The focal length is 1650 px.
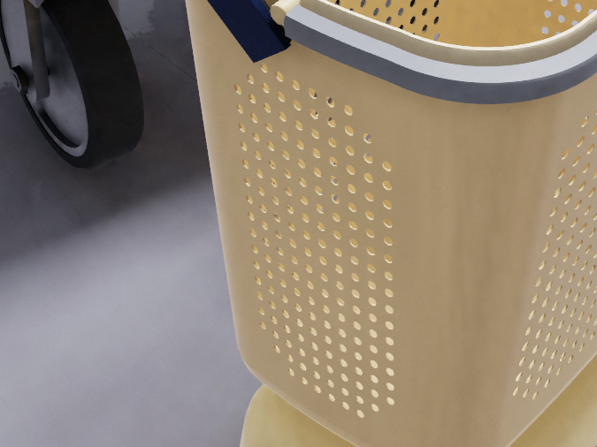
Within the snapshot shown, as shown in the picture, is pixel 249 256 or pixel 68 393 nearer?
pixel 249 256

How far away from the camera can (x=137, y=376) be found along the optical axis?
4.056 ft

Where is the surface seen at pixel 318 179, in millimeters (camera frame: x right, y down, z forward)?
(10, -21, 773)

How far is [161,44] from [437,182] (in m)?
0.839

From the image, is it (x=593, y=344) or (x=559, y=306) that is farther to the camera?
(x=593, y=344)

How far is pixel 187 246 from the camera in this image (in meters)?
1.337

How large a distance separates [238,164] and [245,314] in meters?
0.121

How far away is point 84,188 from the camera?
4.549ft

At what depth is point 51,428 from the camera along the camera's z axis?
120.2 cm

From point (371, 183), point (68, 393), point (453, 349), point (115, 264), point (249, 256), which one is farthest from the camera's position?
point (115, 264)

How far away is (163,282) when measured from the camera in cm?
130.7

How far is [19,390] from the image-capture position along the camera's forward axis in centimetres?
122.8

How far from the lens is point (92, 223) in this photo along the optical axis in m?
1.356

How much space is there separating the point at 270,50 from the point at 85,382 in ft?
1.897

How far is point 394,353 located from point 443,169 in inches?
5.70

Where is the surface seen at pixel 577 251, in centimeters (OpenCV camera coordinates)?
(14.0, 1.4, 82.3)

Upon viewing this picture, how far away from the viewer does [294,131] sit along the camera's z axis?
761 mm
